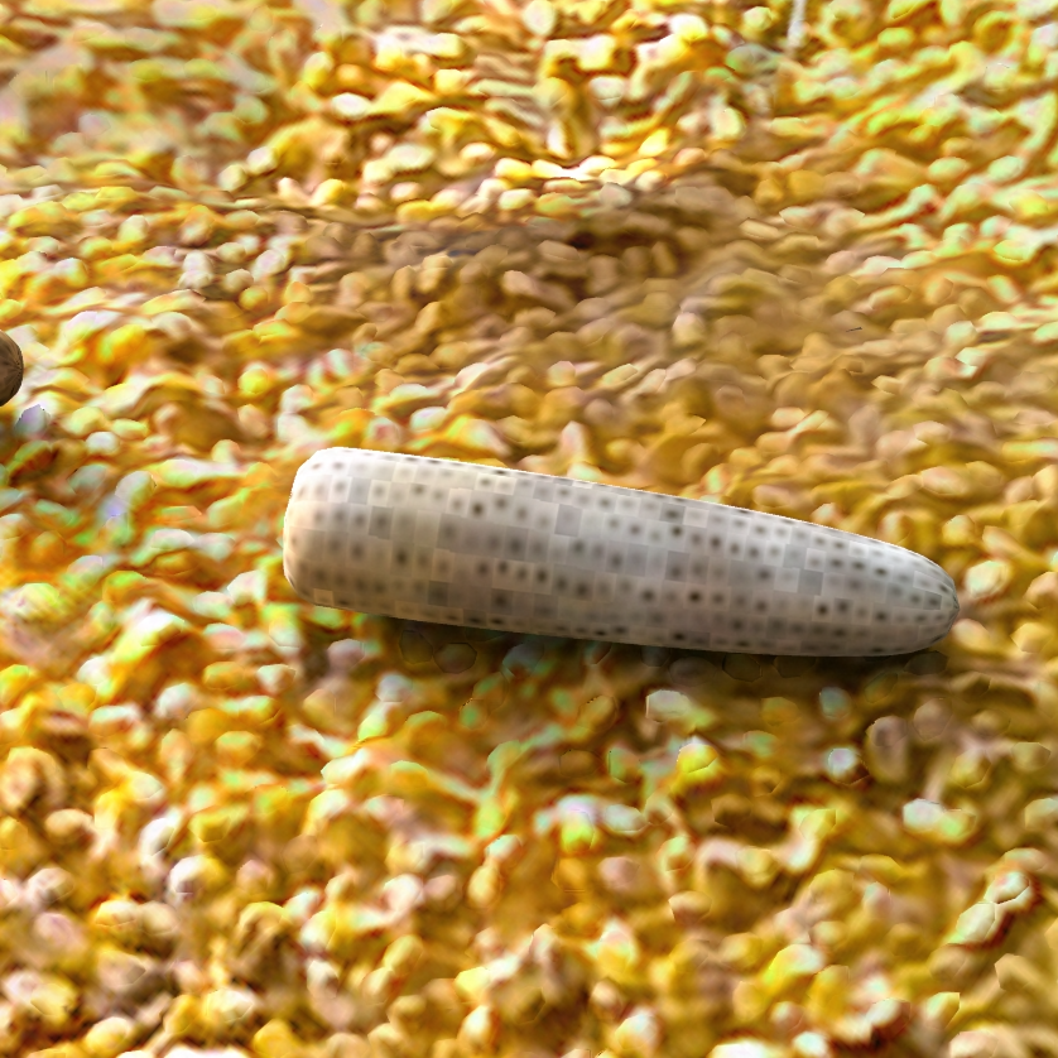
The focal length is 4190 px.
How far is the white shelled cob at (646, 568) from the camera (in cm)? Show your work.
Real size ~ 13.8 cm
Edge pixels: (284, 520), (959, 610)
Size in the image = sqrt((959 - 284)**2 + (610 - 520)**2) = 681 px
Distance = focal length * real size / size in the image = 4190 * 13.8 / 681 = 84.9 cm
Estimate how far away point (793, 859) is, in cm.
83.6
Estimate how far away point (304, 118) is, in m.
1.022
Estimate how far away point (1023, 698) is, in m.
0.856
